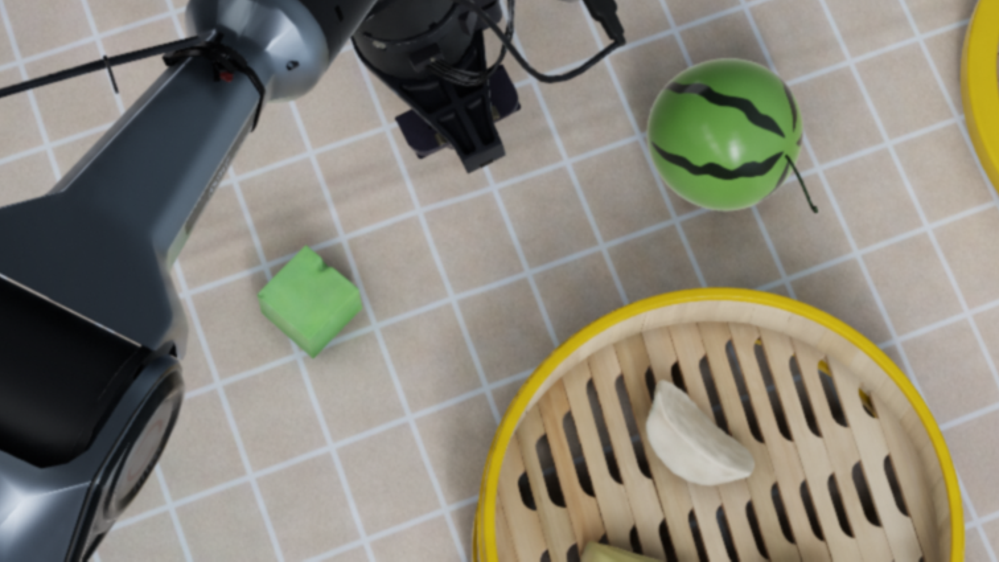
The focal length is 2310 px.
- viewer distance to the green striped watermelon near (744, 114): 42.5 in
- depth at the yellow rimmed bamboo steamer near (871, 377): 42.4 in
- estimated depth of the green block near (290, 302): 42.4 in
- the white dumpling near (703, 451) depth (from camera): 41.2 in
